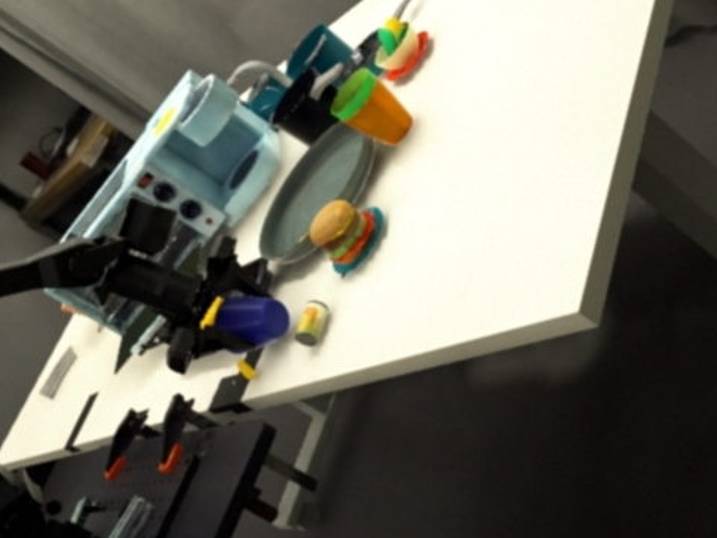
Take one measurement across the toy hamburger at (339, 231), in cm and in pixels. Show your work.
Actual span ~ 7.4 cm
Opposite edges: (314, 219), (366, 245)
Span in the image = sqrt((366 - 314)**2 + (245 - 219)**2) = 58 px
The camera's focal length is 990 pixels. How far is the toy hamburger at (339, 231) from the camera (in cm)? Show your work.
Depth = focal length * actual span / span in the image = 990 * 7.4 / 58 = 126.3 cm
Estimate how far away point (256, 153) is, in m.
1.779
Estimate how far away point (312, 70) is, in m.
1.652
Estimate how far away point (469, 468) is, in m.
2.108
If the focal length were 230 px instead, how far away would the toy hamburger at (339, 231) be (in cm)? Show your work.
Depth = focal length * actual span / span in the image = 230 * 7.4 / 58 = 29.3 cm
